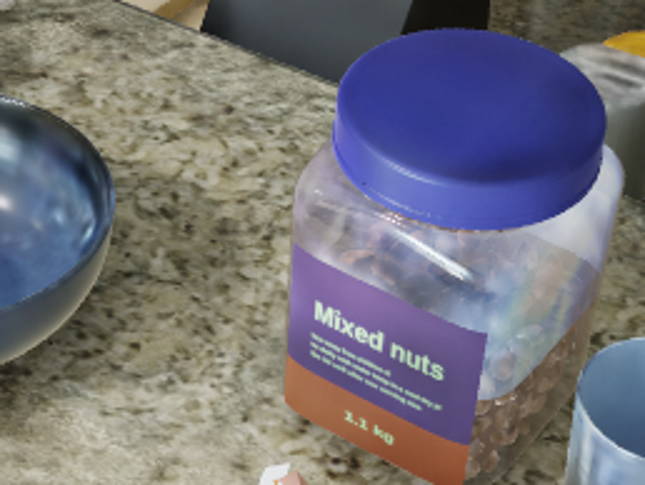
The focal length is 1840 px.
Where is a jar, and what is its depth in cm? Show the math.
Location: (458, 378)
Edge pixels: (287, 303), (594, 321)
Apparent size = √((594 − 287)² + (321 − 303)²) = 308 px
Physical size ≈ 14.3 cm
Distance from the camera = focal length × physical size / apparent size = 1840 × 14.3 / 308 = 85.4 cm
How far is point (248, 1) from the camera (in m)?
1.131
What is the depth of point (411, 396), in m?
0.808
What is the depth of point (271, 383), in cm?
89.0
